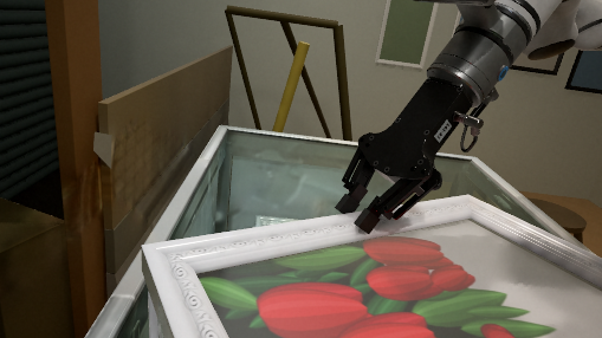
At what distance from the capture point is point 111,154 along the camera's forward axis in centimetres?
125.8

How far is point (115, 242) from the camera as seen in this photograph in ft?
4.477

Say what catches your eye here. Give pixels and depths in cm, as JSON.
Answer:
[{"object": "long yellow pole", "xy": [291, 89], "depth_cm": 158.7}]

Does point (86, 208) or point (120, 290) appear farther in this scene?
point (86, 208)

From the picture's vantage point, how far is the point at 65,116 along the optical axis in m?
1.079

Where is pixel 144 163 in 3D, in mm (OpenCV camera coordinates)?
(-612, -21, 1571)

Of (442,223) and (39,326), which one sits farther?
(39,326)

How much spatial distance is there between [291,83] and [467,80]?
1.284m

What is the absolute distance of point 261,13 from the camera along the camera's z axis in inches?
58.98

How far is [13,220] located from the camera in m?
1.175

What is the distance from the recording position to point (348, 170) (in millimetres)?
381

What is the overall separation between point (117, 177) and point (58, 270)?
1.074 feet

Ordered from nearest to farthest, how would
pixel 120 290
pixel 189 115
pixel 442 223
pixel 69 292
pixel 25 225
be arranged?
pixel 120 290, pixel 442 223, pixel 25 225, pixel 69 292, pixel 189 115

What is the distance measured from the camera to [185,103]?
6.755 ft

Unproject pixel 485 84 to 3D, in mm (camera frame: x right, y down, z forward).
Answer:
(156, -71, 339)

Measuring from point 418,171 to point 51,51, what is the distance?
3.444 ft

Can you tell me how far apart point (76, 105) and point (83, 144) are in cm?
12.2

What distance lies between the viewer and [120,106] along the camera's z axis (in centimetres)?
127.6
